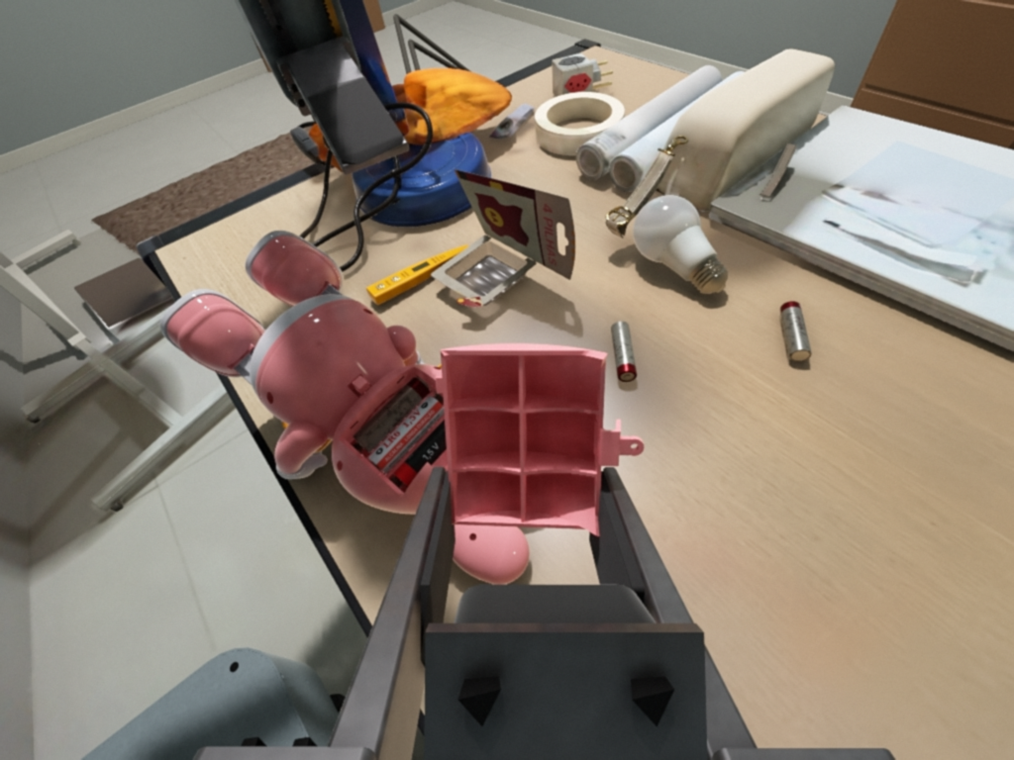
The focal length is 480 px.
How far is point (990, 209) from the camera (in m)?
0.396
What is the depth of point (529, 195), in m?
0.359
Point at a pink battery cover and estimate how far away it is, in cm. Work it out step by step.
Location: (530, 422)
Opposite edges: (445, 430), (643, 446)
Size in pixels = √((643 - 445)² + (446 - 430)²) = 199 px
Actual size ≈ 6.0 cm
Distance from the camera = focal length × actual size / size in pixels = 480 × 6.0 / 199 = 14.5 cm
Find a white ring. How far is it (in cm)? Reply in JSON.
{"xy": [553, 112], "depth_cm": 58.2}
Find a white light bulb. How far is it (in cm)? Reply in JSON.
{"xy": [662, 219], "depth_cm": 38.6}
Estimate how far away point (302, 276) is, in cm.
29.7
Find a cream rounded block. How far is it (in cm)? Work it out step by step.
Location: (716, 152)
Opposite edges: (681, 115), (776, 186)
Size in pixels = √((776 - 681)² + (186 - 115)²) = 119 px
Actual size ≈ 10.9 cm
Distance from the camera = focal length × actual size / size in pixels = 480 × 10.9 / 119 = 44.0 cm
